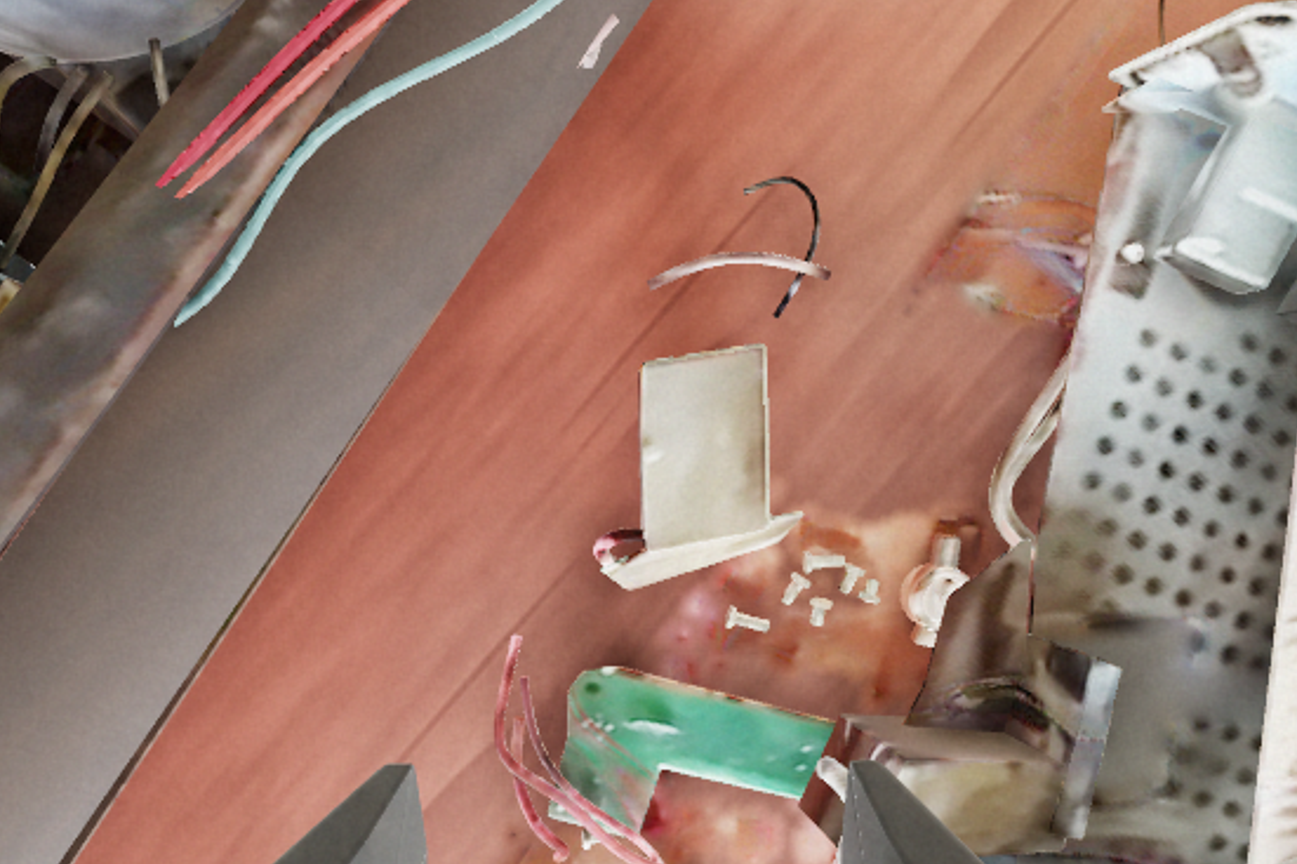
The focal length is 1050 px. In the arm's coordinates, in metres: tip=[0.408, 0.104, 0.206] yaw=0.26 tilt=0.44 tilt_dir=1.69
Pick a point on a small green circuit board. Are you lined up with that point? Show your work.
Small green circuit board: at (745, 738)
Going straight down, the gripper lands at: (604, 582)
Gap right in the picture ~ 0.034 m
Gap up in the picture ~ -0.036 m
Picture right, in the arm's axes = (cos(yaw), sin(yaw)) = (cos(0.26), sin(0.26)) = (0.966, 0.257)
Picture up, in the arm's axes = (-sin(yaw), cos(yaw)) = (-0.257, 0.966)
Move = gap right * picture right + gap up * picture up = 0.034 * (0.966, 0.257) + (-0.036) * (-0.257, 0.966) = (0.042, -0.026) m
Target = tip + move = (0.408, 0.104) + (0.042, -0.026) = (0.450, 0.078) m
Length of the move = sqrt(0.042**2 + (-0.026)**2) = 0.049 m
Lined up (within 0.02 m)? 0.049 >= 0.02, so no
